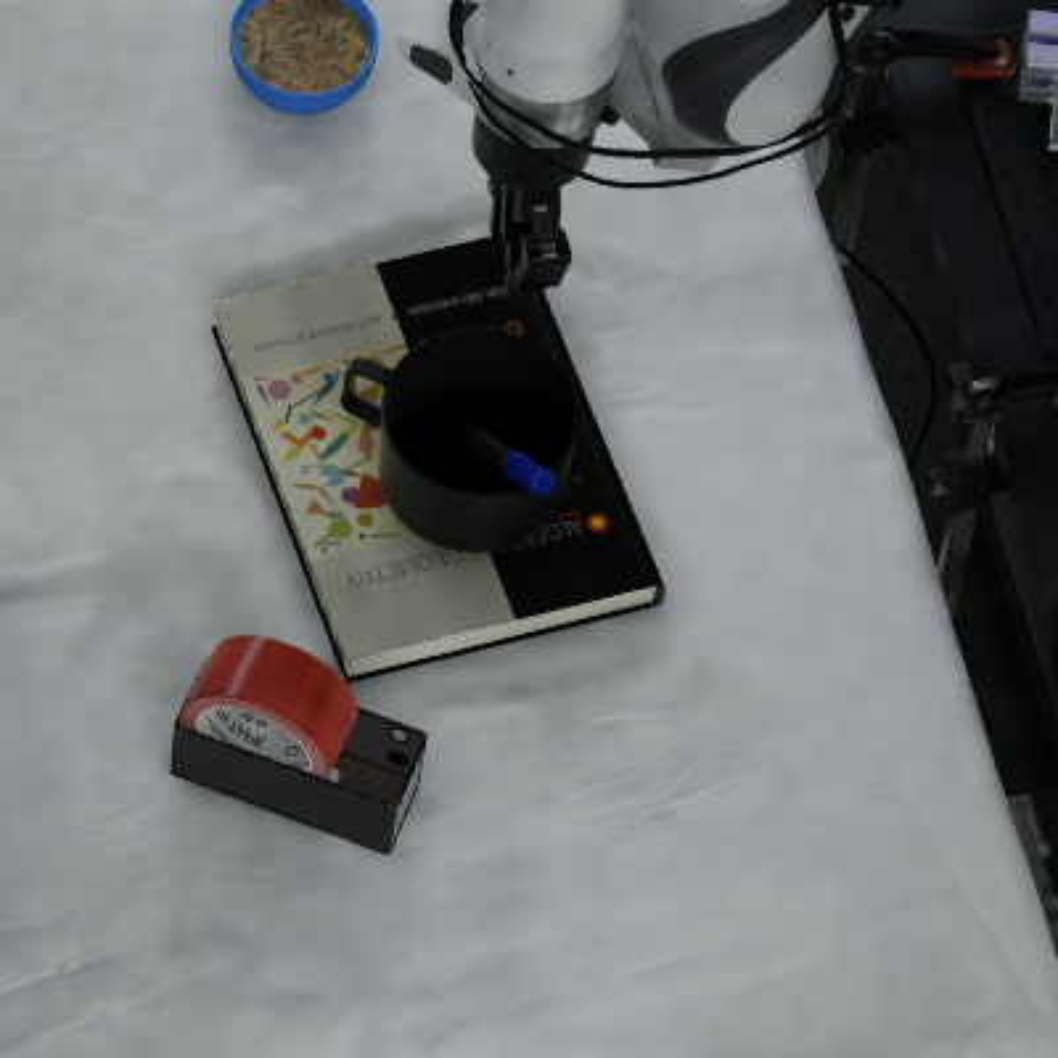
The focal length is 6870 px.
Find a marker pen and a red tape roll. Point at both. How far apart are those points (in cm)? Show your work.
Marker pen: pixel (488, 448), depth ≈ 431.3 cm
Red tape roll: pixel (294, 704), depth ≈ 419.9 cm
Offset across the image ≈ 20.0 cm
Depth offset = 431.3 - 419.9 = 11.4 cm
Total distance = √(offset across the image² + depth offset²) = √(20.0² + 11.4²) = 23.0 cm
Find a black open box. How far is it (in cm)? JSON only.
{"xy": [350, 805], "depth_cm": 424.1}
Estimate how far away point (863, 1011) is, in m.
4.223
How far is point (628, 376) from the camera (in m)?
4.464
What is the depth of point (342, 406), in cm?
436.7
